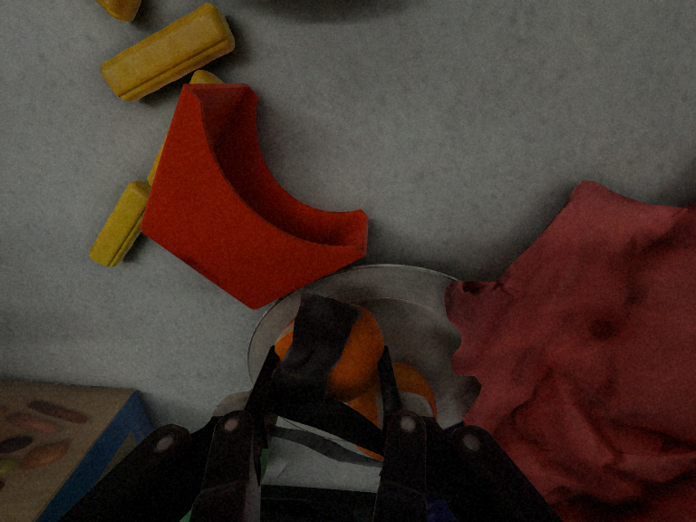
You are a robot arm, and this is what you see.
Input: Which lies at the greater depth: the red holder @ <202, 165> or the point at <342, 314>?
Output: the point at <342, 314>
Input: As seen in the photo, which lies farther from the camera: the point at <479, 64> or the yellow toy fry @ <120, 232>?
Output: the yellow toy fry @ <120, 232>
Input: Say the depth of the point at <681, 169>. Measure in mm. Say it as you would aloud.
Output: one hundred seventeen millimetres
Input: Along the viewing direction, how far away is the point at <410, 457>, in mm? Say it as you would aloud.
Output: seventy-five millimetres
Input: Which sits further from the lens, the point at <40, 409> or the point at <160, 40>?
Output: the point at <40, 409>
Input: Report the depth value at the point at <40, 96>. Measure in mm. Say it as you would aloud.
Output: one hundred five millimetres
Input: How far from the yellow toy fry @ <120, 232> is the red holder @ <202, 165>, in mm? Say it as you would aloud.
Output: seventy-five millimetres
